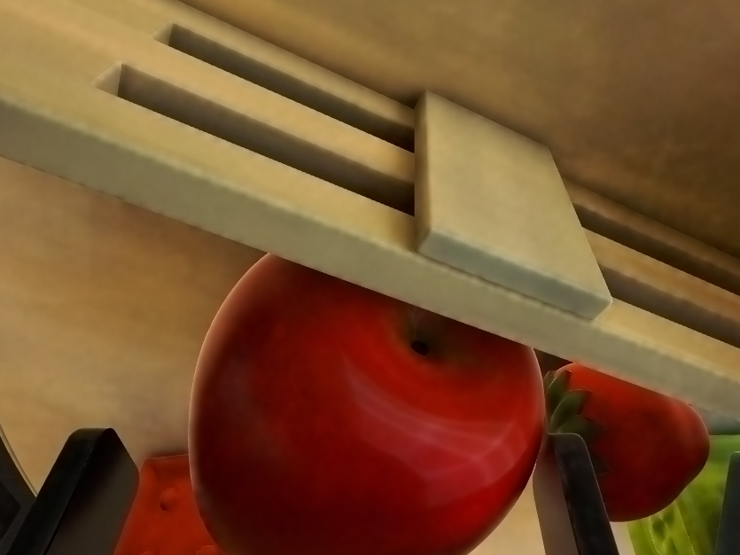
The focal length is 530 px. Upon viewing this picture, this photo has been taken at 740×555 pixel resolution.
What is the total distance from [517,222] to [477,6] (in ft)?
0.145

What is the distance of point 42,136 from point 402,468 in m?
0.068

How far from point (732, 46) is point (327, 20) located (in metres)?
0.078

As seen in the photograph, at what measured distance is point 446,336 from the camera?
10.6 centimetres

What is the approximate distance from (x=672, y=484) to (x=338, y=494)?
0.096 metres

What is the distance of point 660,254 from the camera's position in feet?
0.388

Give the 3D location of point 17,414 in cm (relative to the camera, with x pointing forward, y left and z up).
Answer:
(20.4, 12.9, -5.0)

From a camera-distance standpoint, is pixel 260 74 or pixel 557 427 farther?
pixel 557 427

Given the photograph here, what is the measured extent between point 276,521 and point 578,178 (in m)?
0.093

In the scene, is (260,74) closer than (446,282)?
No

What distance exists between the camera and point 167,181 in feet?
0.223

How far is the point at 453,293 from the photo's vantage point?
7.7 cm

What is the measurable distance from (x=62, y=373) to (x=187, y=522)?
0.221 ft

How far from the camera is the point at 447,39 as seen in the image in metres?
0.100

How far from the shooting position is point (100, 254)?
0.150m

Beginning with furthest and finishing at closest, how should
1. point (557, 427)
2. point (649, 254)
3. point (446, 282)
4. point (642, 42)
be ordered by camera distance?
point (557, 427) → point (649, 254) → point (642, 42) → point (446, 282)

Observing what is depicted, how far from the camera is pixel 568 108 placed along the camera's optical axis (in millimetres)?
107

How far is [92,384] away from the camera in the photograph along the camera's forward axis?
0.189 m

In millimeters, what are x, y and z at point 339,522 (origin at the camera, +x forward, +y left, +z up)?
(88, 5, -39)

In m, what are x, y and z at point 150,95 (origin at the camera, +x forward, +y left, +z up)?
(0.080, 0.033, 0.027)

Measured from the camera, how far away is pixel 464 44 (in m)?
0.100

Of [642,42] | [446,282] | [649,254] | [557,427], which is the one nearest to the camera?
[446,282]

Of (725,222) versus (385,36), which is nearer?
(385,36)
